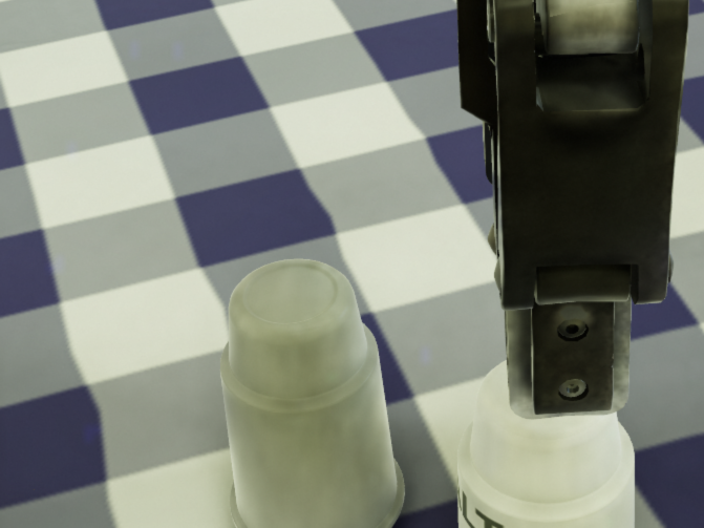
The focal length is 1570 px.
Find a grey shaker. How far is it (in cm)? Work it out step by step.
Pixel: (289, 415)
Edge pixels: (223, 401), (383, 390)
Apparent span = √((383 − 223)² + (401 − 390)²) = 160 px
Physical span ≈ 3.9 cm
Distance = focal length × physical span ÷ apparent span = 1570 × 3.9 ÷ 160 = 38.3 cm
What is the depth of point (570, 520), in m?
0.332
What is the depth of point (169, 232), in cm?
50.5
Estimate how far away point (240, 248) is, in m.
0.496
